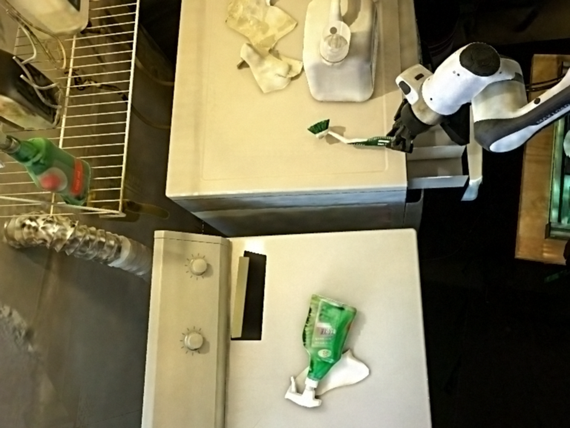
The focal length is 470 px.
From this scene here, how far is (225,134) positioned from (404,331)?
2.268 feet

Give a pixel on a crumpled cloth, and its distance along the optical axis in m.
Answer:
[249,17], 1.333 m

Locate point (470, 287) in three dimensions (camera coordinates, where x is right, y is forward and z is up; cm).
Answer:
(79.2, 201.7, -31.6)

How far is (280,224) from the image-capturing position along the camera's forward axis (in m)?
1.576

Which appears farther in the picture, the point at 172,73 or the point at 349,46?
the point at 172,73

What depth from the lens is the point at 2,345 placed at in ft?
3.591

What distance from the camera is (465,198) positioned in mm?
1242

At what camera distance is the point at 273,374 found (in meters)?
1.192

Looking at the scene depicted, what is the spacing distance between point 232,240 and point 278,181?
0.218 m

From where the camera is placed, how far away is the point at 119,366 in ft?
5.137

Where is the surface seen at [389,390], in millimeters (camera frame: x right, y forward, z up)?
(249, 1126, -421)

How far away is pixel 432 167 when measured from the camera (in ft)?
4.177

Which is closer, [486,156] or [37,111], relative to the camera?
[37,111]

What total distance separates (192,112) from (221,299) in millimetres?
527

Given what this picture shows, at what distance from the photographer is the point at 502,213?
206.7 centimetres

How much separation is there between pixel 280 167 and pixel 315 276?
0.299 metres

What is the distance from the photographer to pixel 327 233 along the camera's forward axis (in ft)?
4.108

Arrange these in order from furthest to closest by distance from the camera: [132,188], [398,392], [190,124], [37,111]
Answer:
1. [132,188]
2. [190,124]
3. [398,392]
4. [37,111]

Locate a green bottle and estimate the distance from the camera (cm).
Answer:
(318, 334), 114.7 cm
